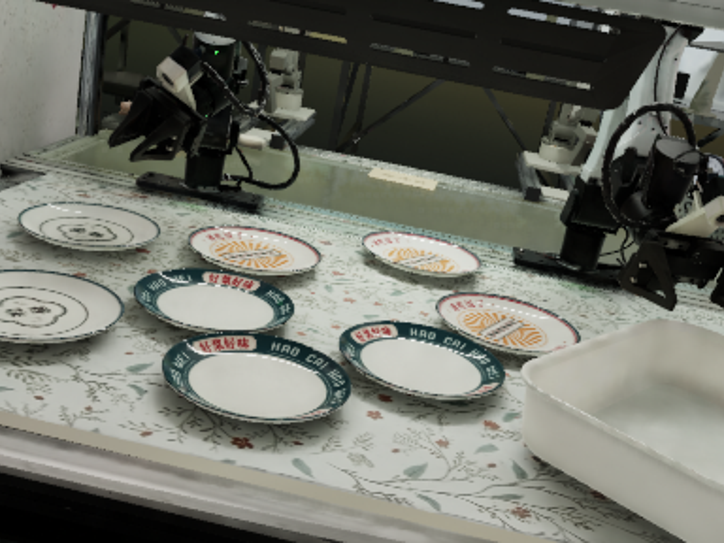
| which nearer the point at [417, 345] vs the point at [57, 87] | The point at [417, 345]. |
| the white plastic bin at [694, 455] → the white plate at [36, 219] length | 838 millimeters. |
| the white plate at [36, 219] z distance from camera | 1158 millimeters. |
